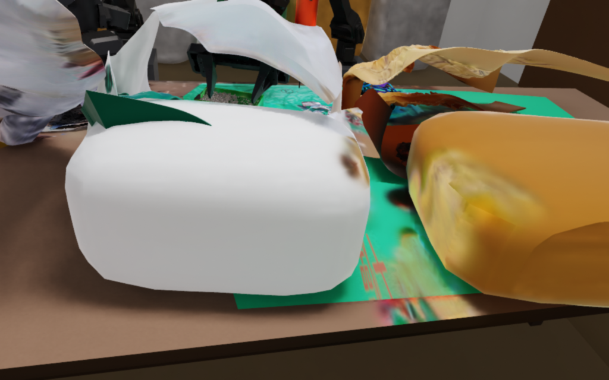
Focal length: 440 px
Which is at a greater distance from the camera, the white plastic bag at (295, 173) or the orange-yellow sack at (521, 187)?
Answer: Of the white plastic bag at (295, 173) and the orange-yellow sack at (521, 187), the camera is farther from the orange-yellow sack.
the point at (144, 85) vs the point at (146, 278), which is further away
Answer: Seen from the camera, of the point at (144, 85) and the point at (146, 278) the further one is the point at (144, 85).
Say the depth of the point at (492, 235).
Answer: From the viewpoint of this photo, the point at (492, 235) is 511 millimeters away.
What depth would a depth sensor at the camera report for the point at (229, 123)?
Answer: Looking through the camera, the point at (229, 123) is about 507 millimeters away.
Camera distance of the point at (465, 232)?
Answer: In this image, the depth of the point at (465, 232) is roughly 535 millimeters.
